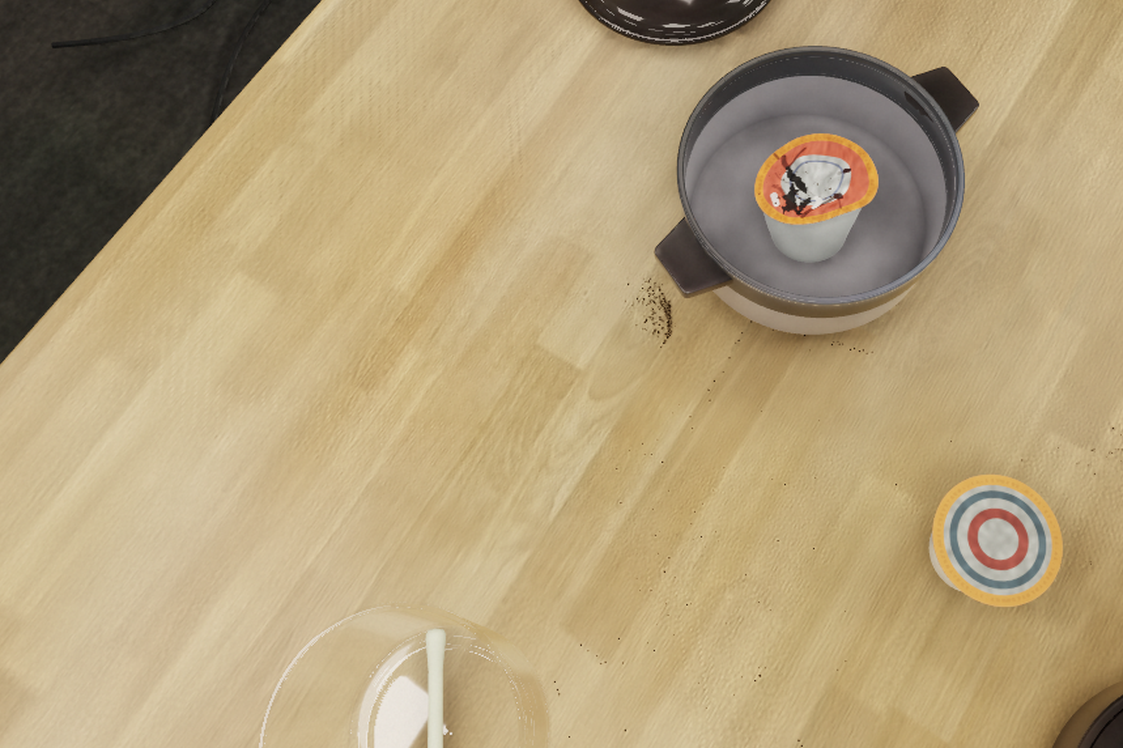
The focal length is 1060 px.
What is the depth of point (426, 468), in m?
0.479
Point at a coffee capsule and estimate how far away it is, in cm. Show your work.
Position in the image: (813, 171)
Edge pixels: (776, 245), (845, 138)
Size in the image = sqrt((845 - 776)^2 + (245 - 138)^2) = 127 px
Actual size ≈ 5.9 cm
Depth = focal length * actual size / size in the image = 1060 * 5.9 / 127 = 49.2 cm
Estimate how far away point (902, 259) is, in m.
0.504
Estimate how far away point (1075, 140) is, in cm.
52.7
